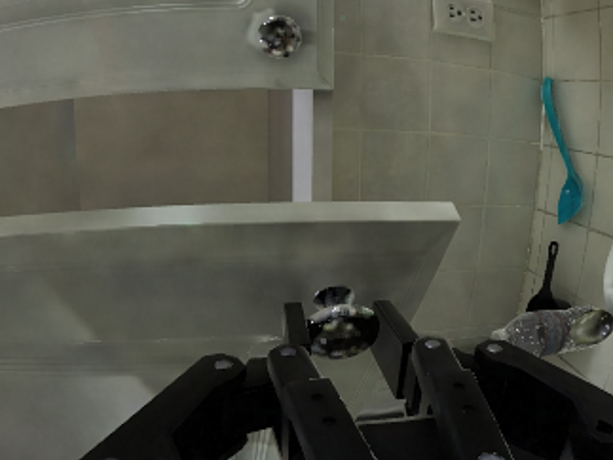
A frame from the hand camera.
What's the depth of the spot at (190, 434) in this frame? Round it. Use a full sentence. The estimated depth of the spot at (190, 434) from the camera is 9 cm.
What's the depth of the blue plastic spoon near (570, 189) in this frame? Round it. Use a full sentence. The estimated depth of the blue plastic spoon near (570, 189) from the camera is 64 cm.
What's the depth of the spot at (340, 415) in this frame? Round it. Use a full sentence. The estimated depth of the spot at (340, 415) from the camera is 9 cm.
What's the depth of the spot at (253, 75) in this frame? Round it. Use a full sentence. The estimated depth of the spot at (253, 75) from the camera is 31 cm.
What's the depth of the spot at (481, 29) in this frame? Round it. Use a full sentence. The estimated depth of the spot at (481, 29) from the camera is 63 cm.
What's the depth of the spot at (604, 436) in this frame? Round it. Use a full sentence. The estimated depth of the spot at (604, 436) from the camera is 8 cm.
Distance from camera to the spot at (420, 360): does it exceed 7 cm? Yep.
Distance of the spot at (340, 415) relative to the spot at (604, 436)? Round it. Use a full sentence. The direct distance between the spot at (604, 436) and the spot at (340, 415) works out to 6 cm.
